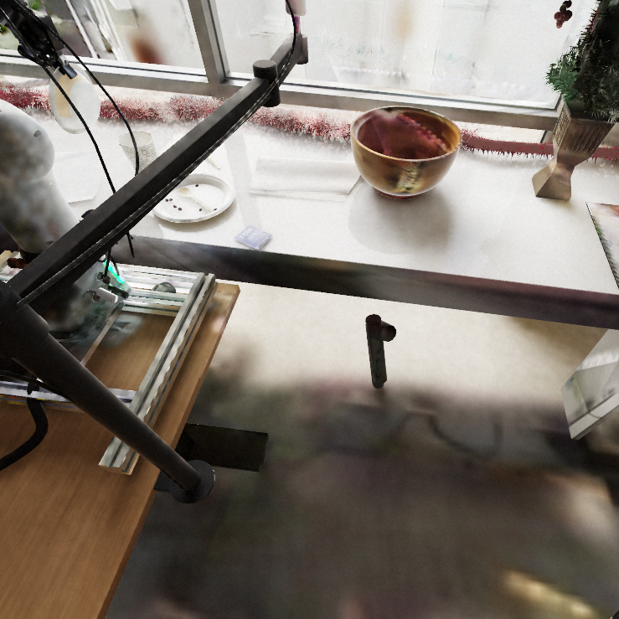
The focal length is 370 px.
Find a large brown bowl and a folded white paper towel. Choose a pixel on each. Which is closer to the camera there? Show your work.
Large brown bowl: pixel (386, 160), depth: about 92.3 cm
Folded white paper towel: pixel (337, 177), depth: about 110.1 cm
Depths: 92.3 < 110.1
Answer: large brown bowl
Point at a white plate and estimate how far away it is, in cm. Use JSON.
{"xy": [213, 190], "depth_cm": 105.9}
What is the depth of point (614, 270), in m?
0.931
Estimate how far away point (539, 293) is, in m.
0.917
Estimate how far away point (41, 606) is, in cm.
55.1
